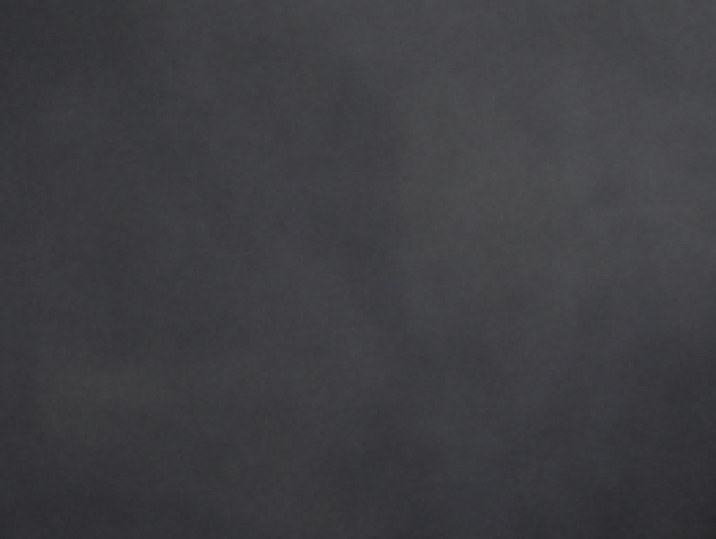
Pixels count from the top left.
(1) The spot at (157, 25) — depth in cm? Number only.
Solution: 16.6
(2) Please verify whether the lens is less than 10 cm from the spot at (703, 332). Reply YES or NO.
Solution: NO
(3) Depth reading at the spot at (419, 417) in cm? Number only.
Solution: 17.4
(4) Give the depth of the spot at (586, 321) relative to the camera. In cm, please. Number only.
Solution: 17.4
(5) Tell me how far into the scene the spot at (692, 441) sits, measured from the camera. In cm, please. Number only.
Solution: 17.7
